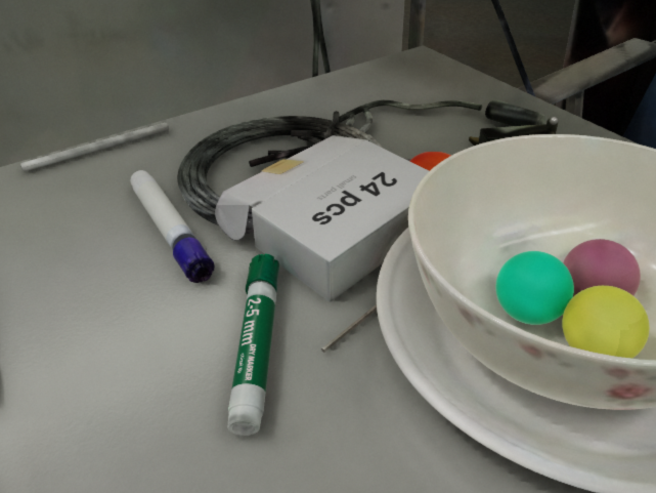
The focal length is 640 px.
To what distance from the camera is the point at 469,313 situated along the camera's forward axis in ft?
0.90

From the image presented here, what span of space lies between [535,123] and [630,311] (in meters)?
0.26

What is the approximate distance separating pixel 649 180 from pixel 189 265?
0.27 m

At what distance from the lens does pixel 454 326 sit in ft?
0.97

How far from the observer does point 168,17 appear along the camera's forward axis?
1093mm

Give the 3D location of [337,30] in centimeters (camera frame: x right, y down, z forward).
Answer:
(1.9, -44.5, 130.5)

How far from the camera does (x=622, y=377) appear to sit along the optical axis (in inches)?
9.92

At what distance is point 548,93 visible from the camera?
2.606 feet

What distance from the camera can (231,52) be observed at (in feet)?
3.92

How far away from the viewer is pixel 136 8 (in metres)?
1.05

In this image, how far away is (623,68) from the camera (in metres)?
0.84

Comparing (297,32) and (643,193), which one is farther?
(297,32)

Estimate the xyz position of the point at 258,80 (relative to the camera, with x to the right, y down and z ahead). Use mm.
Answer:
(-139, -331, 1261)

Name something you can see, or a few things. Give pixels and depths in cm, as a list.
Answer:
- green marker (251, 336): 33.8 cm
- green ball (531, 284): 32.8 cm
- white box (340, 198): 41.3 cm
- coiled black cable (241, 133): 52.9 cm

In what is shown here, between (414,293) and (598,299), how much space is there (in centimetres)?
9.8

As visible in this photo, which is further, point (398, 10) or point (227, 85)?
point (398, 10)

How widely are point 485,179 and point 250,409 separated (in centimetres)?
19.3

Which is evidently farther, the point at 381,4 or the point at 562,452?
the point at 381,4
